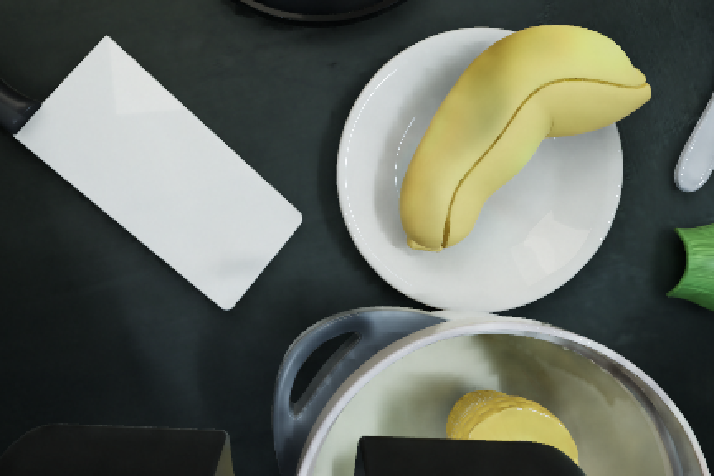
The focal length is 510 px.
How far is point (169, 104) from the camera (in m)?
0.191
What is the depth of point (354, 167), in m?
0.182
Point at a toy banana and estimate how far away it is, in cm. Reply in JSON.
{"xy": [536, 101], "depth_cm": 15.2}
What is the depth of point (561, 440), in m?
0.156
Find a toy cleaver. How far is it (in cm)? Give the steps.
Location: (128, 111)
Endpoints: (61, 174), (146, 72)
Size in the image = sqrt((146 - 61)**2 + (174 - 72)**2) = 133 px
True size ~ 5.0 cm
Distance from the camera = focal length * true size / size in the image = 510 * 5.0 / 133 = 19.2 cm
